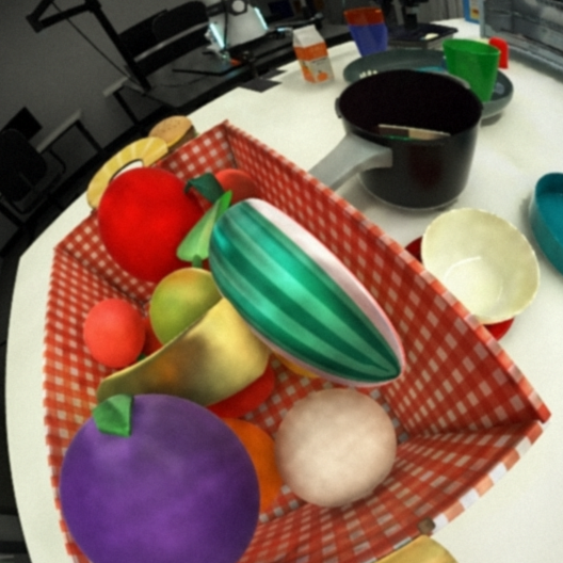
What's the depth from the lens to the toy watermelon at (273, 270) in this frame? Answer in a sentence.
The distance from the camera to the toy watermelon at (273, 270) comes out to 9.7 centimeters.
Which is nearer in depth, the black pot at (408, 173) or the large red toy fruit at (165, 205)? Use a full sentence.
Depth-wise, of the black pot at (408, 173) and the large red toy fruit at (165, 205), the nearer is the large red toy fruit.
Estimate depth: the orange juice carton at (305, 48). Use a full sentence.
The camera is separated from the orange juice carton at (305, 48) by 37.0 centimeters.
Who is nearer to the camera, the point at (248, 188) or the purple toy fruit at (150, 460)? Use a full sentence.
Between the point at (248, 188) and the purple toy fruit at (150, 460), the one that comes first in depth is the purple toy fruit at (150, 460).
